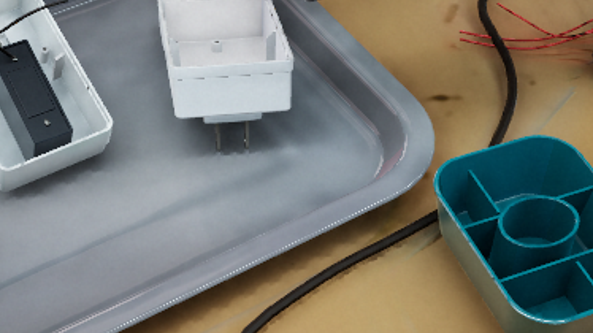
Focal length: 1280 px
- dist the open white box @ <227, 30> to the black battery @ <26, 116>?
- 12.2 cm.
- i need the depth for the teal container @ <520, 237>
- 53.4 cm.
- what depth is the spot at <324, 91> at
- 59.3 cm.
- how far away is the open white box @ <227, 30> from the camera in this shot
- 61.0 cm.
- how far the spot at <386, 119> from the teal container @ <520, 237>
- 8.2 cm.
